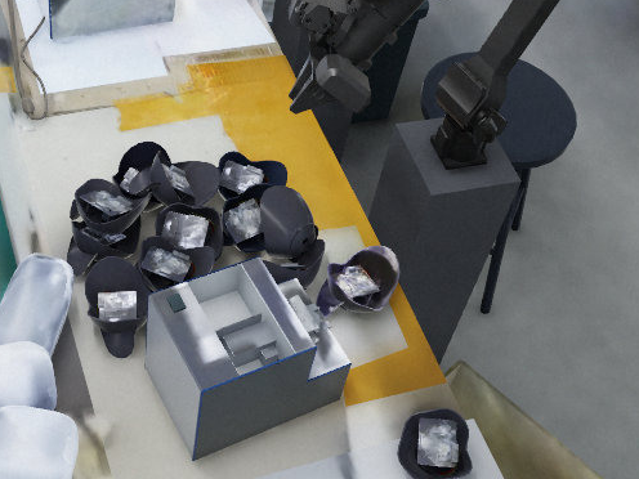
Is it the case that the grey step-shaped machine located at (206,368) lies farther from the camera than the spot at pixel (629,356)? Yes or no? Answer: no
Which is the far one, the spot at pixel (479,381) or the spot at pixel (427,381)? Answer: The spot at pixel (479,381) lies farther out.
Compute the norm of the vector from the spot at pixel (494,52) to the spot at pixel (427,381). I need it in cm. Answer: Close to 44 cm.
85 cm — is the spot at pixel (335,166) closer than that to the camera? Yes or no? Answer: no
distance from camera to the spot at pixel (445,31) (cm)? Answer: The camera is 289 cm from the spot at pixel (445,31).
